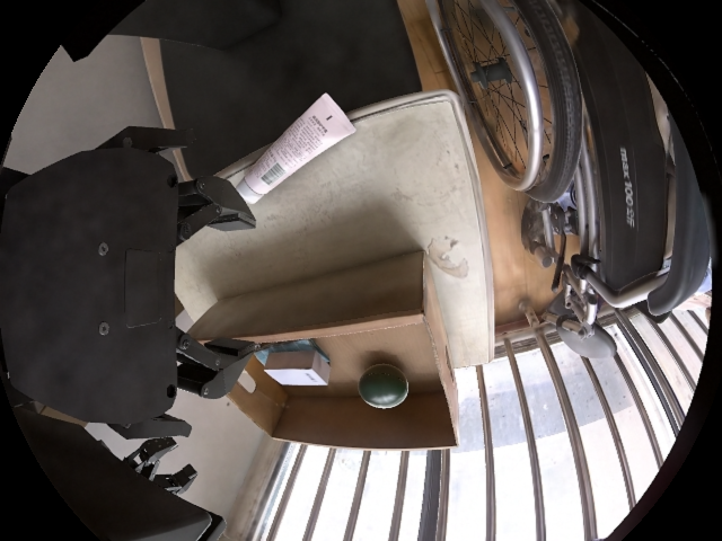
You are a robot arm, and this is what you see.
Report the depth value at the pink cream tube at x=283, y=162.
Options: 126 mm | 234 mm
234 mm
How far is the small white carton at x=302, y=362 from me, looking through this camera?
Options: 358 mm | 76 mm | 779 mm | 165 mm
358 mm
closer one? the wheelchair at x=623, y=149 / the dark green round container at x=390, y=370
Options: the dark green round container | the wheelchair
the wheelchair
So how far away from us is point x=195, y=253 in this picture?
Options: 353 mm | 1054 mm | 732 mm | 509 mm
353 mm
I'd like to know which is nearer the camera: point x=546, y=49 or point x=586, y=168.
Options: point x=546, y=49 | point x=586, y=168
point x=546, y=49
Compute the norm of the vector from the dark green round container at x=390, y=370 to the small white carton at x=302, y=362.
Options: 227 mm | 129 mm
129 mm
